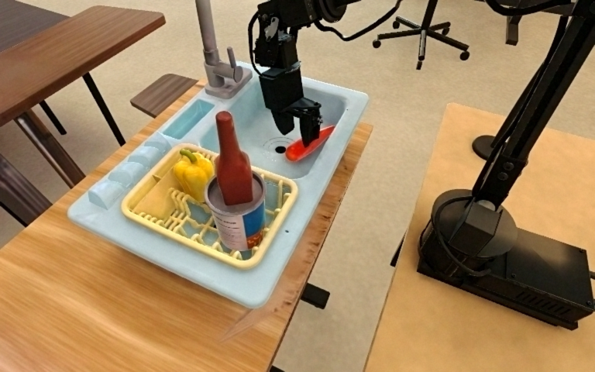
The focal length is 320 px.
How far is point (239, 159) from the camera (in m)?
0.304
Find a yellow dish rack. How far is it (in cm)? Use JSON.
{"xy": [151, 205], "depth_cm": 38.5}
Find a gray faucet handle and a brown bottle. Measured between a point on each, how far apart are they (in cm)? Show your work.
Gray faucet handle: at (239, 70), depth ≈ 49.3 cm
Brown bottle: at (231, 163), depth ≈ 30.1 cm
Offset in the image plane ≈ 15.9 cm
Depth offset = 49.3 - 30.1 = 19.2 cm
Distance = √(offset in the image plane² + depth offset²) = √(15.9² + 19.2²) = 24.9 cm
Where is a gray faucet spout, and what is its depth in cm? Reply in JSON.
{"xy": [208, 36], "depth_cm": 46.3}
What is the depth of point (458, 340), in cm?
39.7
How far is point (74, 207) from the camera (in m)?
0.377
